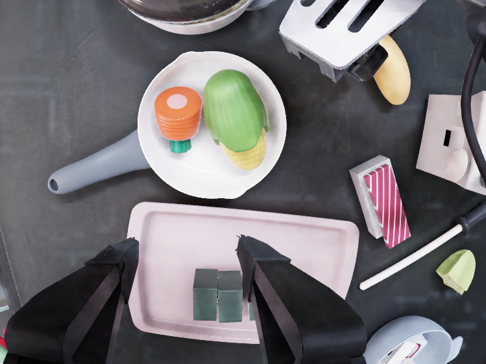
Operator: Compared with the jaws, is the dark handled utensil at x=464, y=228 on the left or the right? Answer in a sentence.
Robot: To line up with the dark handled utensil at x=464, y=228, the gripper must shift right.
Operator: How far forward of the tool tip is the pink striped block at x=387, y=219, along the tool axis? Answer in a sentence.
Robot: The fingertips would come level with the pink striped block at x=387, y=219 after a forward move of 0.082 m.
Operator: Estimate the distance from the fingertips to the spot at x=483, y=281. Answer in a sentence.
Robot: The separation between the fingertips and the spot at x=483, y=281 measures 0.421 m.
Operator: I need the approach-axis distance from the fingertips to the spot at x=315, y=129. Answer in a sentence.
Robot: Moving straight along its axis, the tool tip reaches the level of the spot at x=315, y=129 after 0.136 m.
Operator: Can you tell how far the dark handled utensil at x=464, y=228 is from the camera? Answer in a sentence.
Robot: Measured from the camera, the dark handled utensil at x=464, y=228 is 0.254 m away.
Operator: How much more forward travel do the fingers need to be level with the spot at x=462, y=257? Answer in a sentence.
Robot: Looking down the gripper's axis, the fingertips are behind the spot at x=462, y=257 by 0.065 m.
Operator: With respect to the gripper, is the spot at x=462, y=257 located on the left or on the right? Answer in a sentence.
Robot: In the photo, the spot at x=462, y=257 is found to the right of the gripper.
